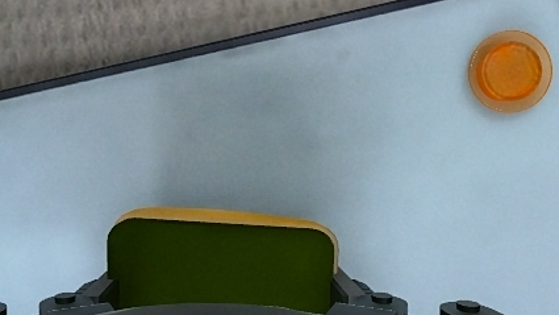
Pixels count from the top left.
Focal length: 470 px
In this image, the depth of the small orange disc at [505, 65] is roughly 17.9 cm.
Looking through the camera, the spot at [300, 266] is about 13.7 cm away.
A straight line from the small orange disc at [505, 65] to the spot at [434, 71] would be 2.4 cm long.
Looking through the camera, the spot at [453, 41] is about 18.5 cm away.
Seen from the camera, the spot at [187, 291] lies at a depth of 13.5 cm.
